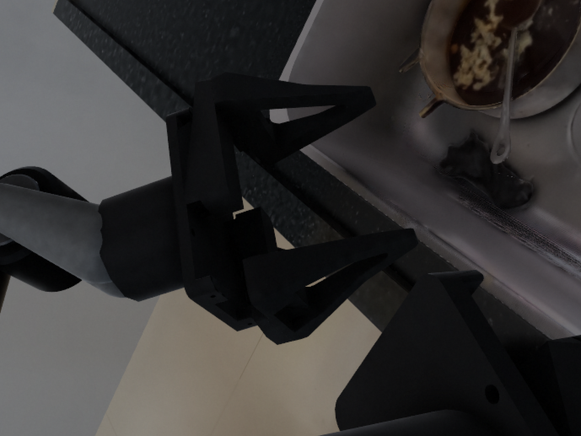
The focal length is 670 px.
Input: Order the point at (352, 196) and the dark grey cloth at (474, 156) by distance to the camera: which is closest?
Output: point at (352, 196)
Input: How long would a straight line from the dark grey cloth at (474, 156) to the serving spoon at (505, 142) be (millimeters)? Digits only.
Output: 142
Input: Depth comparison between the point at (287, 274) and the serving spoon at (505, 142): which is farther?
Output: serving spoon at (505, 142)
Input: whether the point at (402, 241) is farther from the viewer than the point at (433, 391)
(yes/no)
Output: Yes
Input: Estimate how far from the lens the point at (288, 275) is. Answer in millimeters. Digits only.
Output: 285
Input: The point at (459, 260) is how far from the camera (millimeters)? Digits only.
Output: 605
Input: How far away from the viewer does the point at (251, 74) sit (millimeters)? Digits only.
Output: 917
